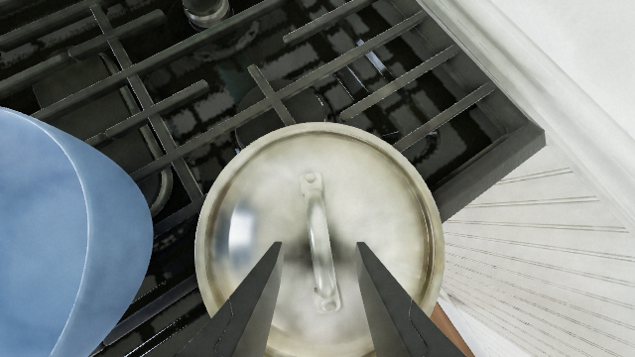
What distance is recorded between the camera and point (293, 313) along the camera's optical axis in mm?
133

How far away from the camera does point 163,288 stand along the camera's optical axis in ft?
0.627

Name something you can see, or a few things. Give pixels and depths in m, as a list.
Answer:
- stove grate (519, 127): 0.174 m

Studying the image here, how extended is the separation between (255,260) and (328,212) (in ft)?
0.216

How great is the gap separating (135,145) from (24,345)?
6.59 inches

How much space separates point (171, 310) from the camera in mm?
175

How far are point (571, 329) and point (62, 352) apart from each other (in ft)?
2.364

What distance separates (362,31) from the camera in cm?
22.5

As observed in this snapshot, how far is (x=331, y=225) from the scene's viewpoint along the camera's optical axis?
13.7 centimetres

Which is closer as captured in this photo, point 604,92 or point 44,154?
point 44,154

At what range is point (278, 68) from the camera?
0.816ft

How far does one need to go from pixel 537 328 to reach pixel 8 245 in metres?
0.895

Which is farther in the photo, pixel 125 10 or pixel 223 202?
pixel 125 10

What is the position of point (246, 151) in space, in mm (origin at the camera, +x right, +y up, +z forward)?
(-61, 24, 160)

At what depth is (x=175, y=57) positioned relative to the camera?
188mm

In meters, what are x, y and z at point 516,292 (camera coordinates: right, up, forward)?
(0.481, -0.275, 0.445)

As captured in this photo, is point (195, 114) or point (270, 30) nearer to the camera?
point (195, 114)

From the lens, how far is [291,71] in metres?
0.248
